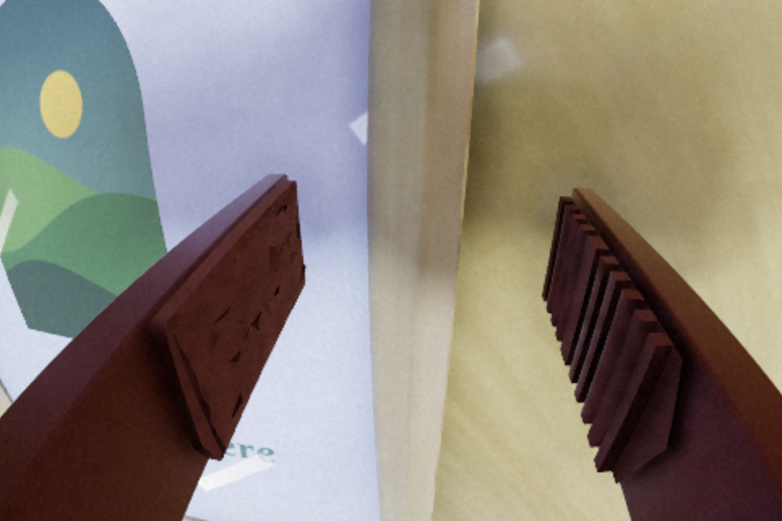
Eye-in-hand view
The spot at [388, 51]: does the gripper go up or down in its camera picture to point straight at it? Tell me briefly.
In the picture, up.
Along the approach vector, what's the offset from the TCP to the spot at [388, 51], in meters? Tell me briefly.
About 0.009 m along the axis.
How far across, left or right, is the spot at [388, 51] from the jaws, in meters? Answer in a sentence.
It comes to 0.007 m left.
